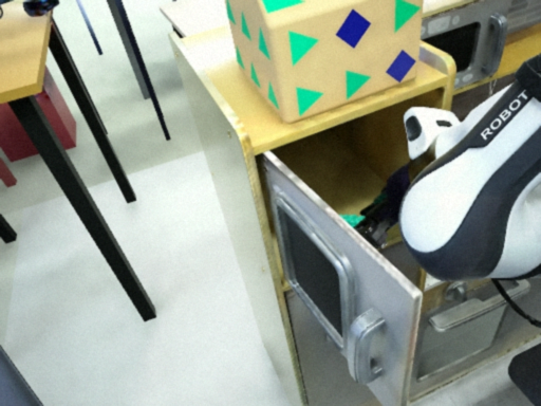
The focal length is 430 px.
[request] farther from camera: the surface at x=344, y=256 than the oven knob at x=461, y=289?
Options: Yes | No
[reply] No
[request] Which one is less deep in the scene, the door at x=331, y=291 or the surface at x=445, y=201?
Options: the door at x=331, y=291 | the surface at x=445, y=201
[reply] the surface at x=445, y=201
[request] does the surface at x=502, y=398 sit closer to the lens than the surface at x=228, y=287 does
Options: Yes | No
[reply] Yes
